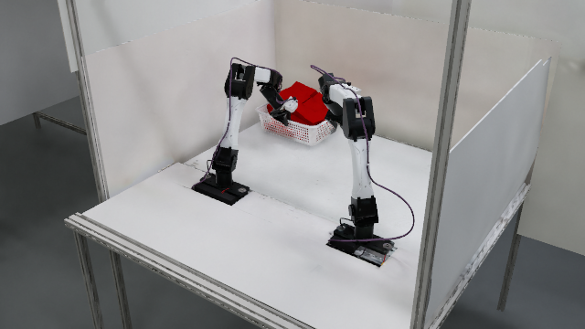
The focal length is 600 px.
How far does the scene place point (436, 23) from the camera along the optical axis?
7.743 ft

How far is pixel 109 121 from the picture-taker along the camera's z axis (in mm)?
2159

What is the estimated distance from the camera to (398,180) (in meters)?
2.353

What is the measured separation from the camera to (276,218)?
83.20 inches

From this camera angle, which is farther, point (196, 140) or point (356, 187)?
point (196, 140)

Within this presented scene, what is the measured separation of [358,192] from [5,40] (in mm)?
1970

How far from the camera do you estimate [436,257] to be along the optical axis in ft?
5.078

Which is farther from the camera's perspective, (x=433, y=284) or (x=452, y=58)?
(x=433, y=284)

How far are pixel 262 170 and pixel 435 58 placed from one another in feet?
2.740

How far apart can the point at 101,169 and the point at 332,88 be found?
2.942ft

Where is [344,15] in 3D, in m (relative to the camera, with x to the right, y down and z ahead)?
(0.223, -0.641, 2.576)

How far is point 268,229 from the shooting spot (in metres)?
2.055

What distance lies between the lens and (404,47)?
247.9cm

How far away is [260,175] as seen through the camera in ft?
7.840

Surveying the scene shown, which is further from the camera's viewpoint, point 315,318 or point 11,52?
point 11,52

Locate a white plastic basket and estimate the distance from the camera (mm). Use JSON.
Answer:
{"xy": [264, 115], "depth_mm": 2663}

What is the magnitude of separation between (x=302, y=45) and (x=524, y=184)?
1.149m

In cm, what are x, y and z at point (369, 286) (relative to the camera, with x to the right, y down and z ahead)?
(23.3, 36.8, 179.8)
